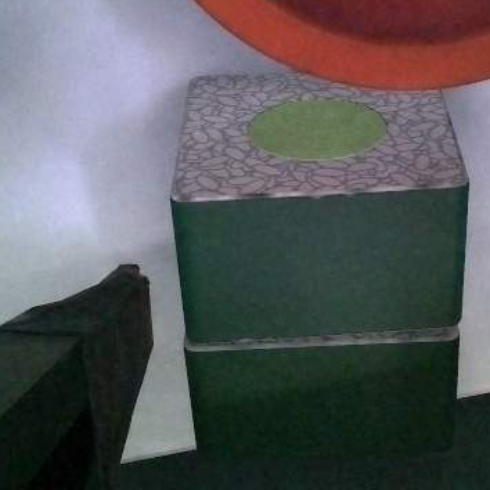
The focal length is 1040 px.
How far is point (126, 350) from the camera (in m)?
0.132
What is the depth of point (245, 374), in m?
0.140
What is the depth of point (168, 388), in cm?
19.0
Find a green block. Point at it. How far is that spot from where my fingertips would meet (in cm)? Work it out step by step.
Where the fingertips would meet: pixel (335, 276), depth: about 15.0 cm
Green block: pixel (352, 180), depth: about 12.7 cm
Ahead = object depth - fingertip depth = 12.7 - 15.0 = -2.3 cm
Right of the fingertips: about 0.2 cm
Down from the fingertips: about -1.4 cm
Total distance = sqrt(ahead^2 + right^2 + down^2) = sqrt((-2.3)^2 + 0.2^2 + (-1.4)^2) = 2.7 cm
